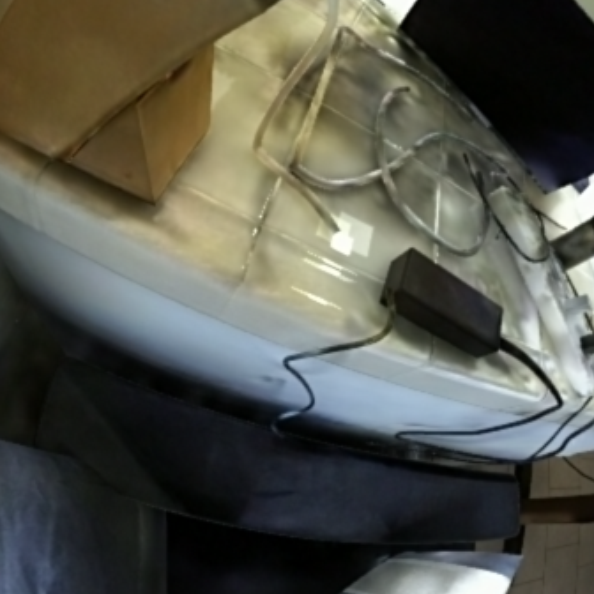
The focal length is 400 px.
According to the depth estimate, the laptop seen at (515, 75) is 36.9 cm from the camera.
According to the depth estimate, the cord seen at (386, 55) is 41.8 cm from the camera.
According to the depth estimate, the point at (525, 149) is 44.7 cm from the camera.
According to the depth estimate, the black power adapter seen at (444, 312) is 27.9 cm from the camera.
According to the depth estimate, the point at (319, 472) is 55.4 cm from the camera.
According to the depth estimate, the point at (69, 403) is 46.4 cm from the camera.
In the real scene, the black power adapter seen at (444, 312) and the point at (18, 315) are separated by 60.1 cm, point to point.
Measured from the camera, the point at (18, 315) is 52.8 cm away.
